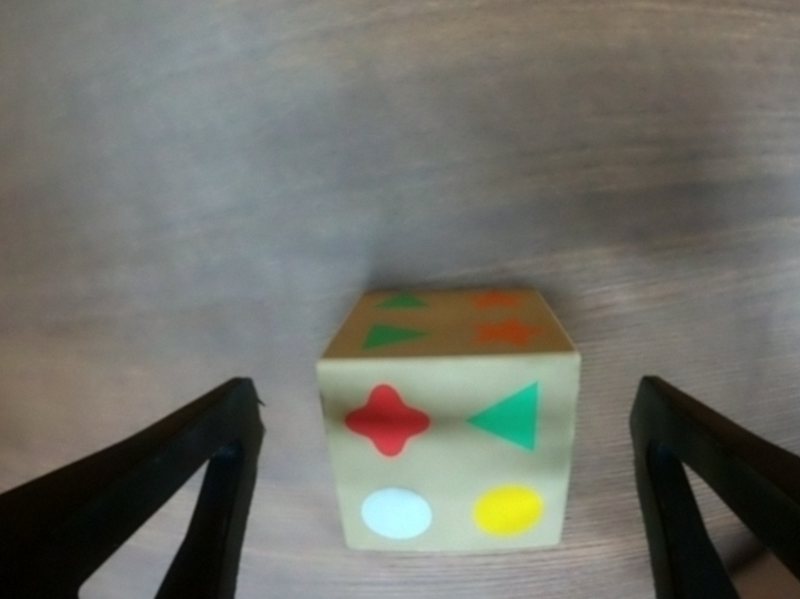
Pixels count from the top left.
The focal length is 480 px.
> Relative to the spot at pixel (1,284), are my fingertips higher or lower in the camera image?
Lower
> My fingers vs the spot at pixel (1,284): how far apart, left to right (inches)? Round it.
Left by 7 inches
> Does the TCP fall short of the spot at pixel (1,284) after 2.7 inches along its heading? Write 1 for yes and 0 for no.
0
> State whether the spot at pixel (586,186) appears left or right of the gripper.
Right
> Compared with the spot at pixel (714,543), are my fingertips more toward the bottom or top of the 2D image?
Top
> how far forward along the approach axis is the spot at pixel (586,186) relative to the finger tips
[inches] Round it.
~2 inches
